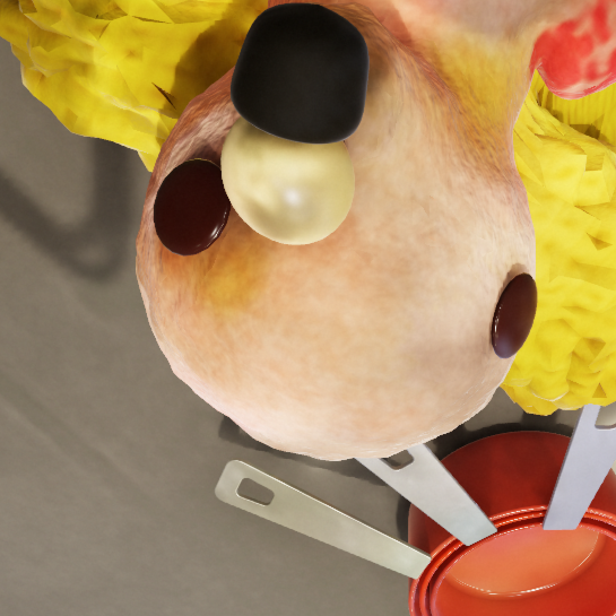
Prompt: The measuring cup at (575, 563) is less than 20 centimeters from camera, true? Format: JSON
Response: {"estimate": false}

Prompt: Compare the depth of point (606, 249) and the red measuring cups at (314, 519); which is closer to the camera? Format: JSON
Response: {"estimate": "point (606, 249)"}

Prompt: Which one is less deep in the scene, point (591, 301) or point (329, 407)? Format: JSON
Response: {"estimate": "point (329, 407)"}

